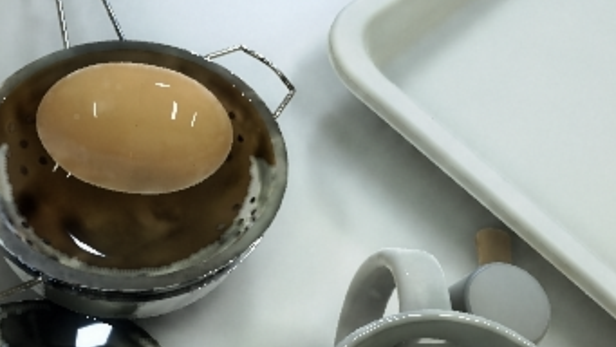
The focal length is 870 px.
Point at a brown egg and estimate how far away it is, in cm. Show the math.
Pixel: (89, 127)
Opposite edges: (36, 128), (230, 128)
Span in pixels = 230 − 36 = 194 px
Physical span ≈ 6.2 cm
Depth = focal length × physical span / span in pixels = 870 × 6.2 / 194 = 27.8 cm
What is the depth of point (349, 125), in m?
0.370
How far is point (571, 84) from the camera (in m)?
0.424
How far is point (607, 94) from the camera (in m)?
0.428
